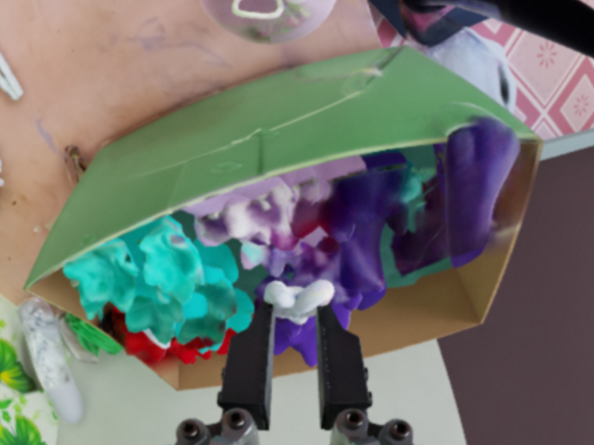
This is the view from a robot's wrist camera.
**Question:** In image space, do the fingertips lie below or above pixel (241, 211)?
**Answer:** Below.

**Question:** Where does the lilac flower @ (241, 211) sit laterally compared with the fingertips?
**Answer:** 22mm left.

